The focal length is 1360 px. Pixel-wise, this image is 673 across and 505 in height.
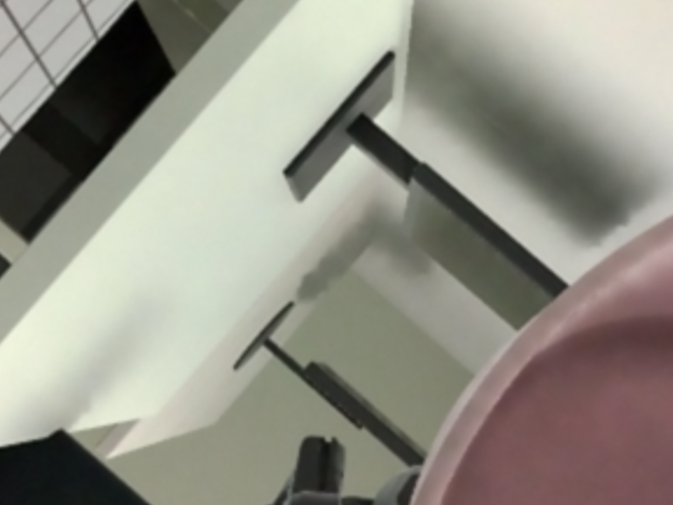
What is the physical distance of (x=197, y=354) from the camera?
205.2 centimetres

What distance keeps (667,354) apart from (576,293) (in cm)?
8.4

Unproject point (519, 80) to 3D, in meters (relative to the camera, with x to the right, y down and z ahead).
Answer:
(0.190, -0.178, 1.430)

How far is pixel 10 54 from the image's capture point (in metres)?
0.74

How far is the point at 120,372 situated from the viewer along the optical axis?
1557mm

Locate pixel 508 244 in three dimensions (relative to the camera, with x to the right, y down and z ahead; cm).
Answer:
(16.5, -0.8, 131.6)

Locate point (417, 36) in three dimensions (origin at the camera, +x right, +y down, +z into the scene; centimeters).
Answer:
(9.3, -24.9, 158.3)

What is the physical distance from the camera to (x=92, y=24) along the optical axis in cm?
81.8

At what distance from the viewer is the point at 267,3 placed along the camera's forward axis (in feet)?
3.30

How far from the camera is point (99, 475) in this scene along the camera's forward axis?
56.96 inches

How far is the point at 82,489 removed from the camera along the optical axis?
1423 mm

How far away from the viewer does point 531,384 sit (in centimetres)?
16.9

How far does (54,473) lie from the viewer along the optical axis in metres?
1.42
